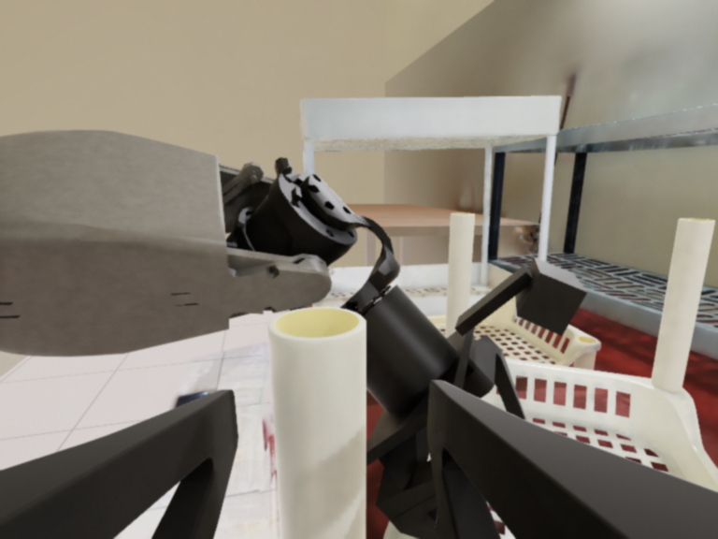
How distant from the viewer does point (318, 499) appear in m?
0.08

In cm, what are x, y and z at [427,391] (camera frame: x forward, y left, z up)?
(21.3, -3.7, -6.6)

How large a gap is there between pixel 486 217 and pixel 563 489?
0.78 meters

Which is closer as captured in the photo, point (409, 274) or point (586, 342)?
point (586, 342)

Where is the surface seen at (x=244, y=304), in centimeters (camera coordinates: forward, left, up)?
(21.4, 6.2, -1.9)

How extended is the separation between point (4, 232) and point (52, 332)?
0.195 feet

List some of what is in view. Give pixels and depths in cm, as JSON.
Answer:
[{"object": "white basket", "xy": [676, 437], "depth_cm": 28.4}, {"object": "white tube", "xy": [319, 440], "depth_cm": 7.5}, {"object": "grey shoe rack", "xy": [639, 134], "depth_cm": 46.9}]

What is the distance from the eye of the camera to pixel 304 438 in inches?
2.97

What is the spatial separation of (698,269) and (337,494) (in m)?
0.31

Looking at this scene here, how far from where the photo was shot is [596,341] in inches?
16.83

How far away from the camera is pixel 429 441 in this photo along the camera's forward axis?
0.280ft

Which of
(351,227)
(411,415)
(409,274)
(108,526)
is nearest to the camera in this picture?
(108,526)

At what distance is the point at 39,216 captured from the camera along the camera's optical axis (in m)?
0.16

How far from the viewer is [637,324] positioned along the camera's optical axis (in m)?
0.49

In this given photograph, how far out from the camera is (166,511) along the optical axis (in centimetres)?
7.0

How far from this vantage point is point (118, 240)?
0.545 feet

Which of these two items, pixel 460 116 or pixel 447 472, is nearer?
pixel 447 472

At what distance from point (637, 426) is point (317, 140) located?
18.32 inches
